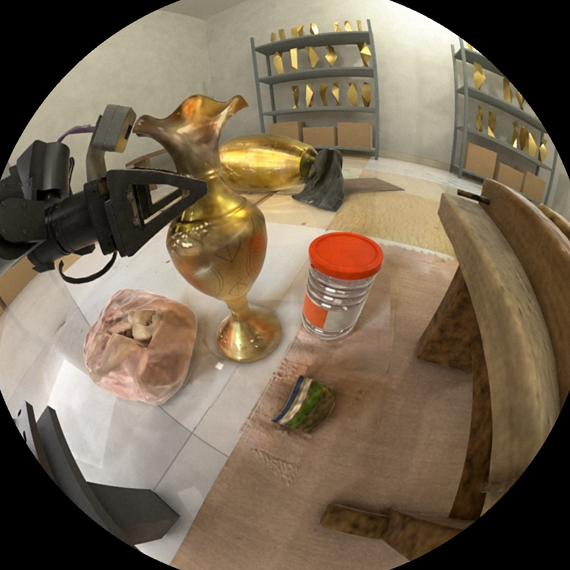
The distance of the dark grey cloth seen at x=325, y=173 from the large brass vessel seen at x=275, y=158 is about 21.3 centimetres.
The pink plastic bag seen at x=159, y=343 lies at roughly 24.4 centimetres from the camera.
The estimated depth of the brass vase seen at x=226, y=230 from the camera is 17.9 centimetres.
